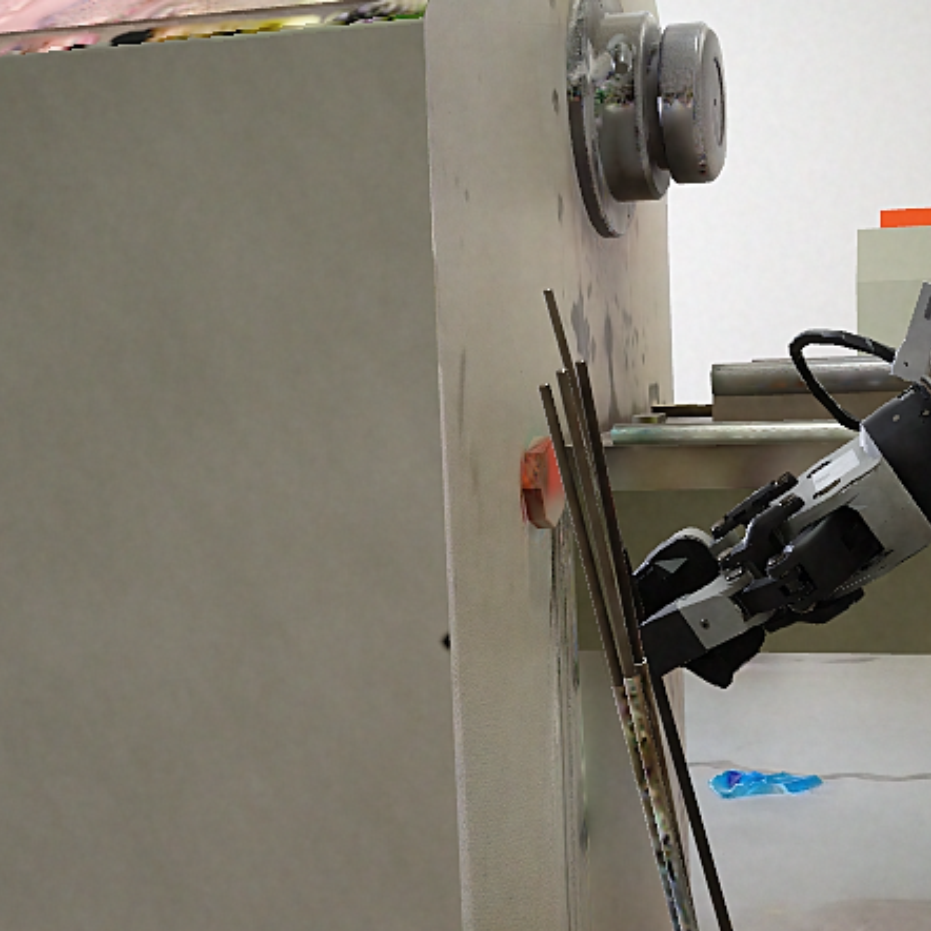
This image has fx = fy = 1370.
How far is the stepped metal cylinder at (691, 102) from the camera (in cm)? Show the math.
Actual size ≈ 11.6 cm
Edges: (691, 23), (691, 183)
Apparent size = 183 - 23 = 160 px
Distance from the camera = focal length × actual size / apparent size = 1370 × 11.6 / 160 = 99.3 cm
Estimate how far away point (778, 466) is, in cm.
93.5
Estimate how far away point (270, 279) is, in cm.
73.2
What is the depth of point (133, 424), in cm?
75.8
